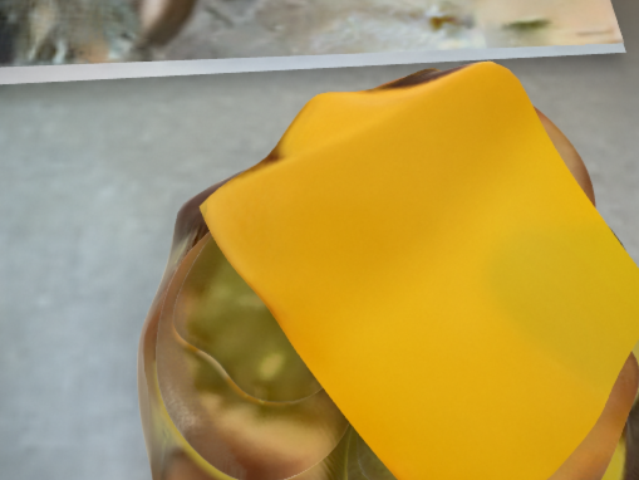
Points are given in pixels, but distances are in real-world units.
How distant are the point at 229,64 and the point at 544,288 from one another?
0.130m

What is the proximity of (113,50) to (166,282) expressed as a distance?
100mm

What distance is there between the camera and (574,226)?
210mm

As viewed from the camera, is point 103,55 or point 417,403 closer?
point 417,403

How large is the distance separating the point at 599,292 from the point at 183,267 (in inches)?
3.24

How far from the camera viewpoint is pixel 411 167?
207 millimetres

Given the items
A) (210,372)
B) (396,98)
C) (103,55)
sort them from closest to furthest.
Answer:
(210,372), (396,98), (103,55)

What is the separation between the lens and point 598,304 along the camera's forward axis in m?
0.201

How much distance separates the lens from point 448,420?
177mm

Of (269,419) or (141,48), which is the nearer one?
(269,419)

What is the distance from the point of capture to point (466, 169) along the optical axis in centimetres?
21.0

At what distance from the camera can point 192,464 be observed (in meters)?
0.194

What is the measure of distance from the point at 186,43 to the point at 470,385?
0.504ft

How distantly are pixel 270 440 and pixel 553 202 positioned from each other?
7.5 centimetres

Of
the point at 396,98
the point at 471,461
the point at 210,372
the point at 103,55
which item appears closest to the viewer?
the point at 471,461

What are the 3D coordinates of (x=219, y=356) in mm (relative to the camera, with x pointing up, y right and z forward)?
(-22, -19, 194)

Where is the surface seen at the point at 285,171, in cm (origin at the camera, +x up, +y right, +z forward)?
(1.4, -0.7, 20.6)

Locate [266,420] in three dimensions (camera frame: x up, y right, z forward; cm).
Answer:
(-3.3, -1.0, 19.2)

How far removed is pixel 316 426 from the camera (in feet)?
0.630

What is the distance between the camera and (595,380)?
18.9 centimetres

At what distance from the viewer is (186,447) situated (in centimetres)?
19.6

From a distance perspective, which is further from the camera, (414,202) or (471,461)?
(414,202)

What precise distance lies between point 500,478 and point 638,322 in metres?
0.048
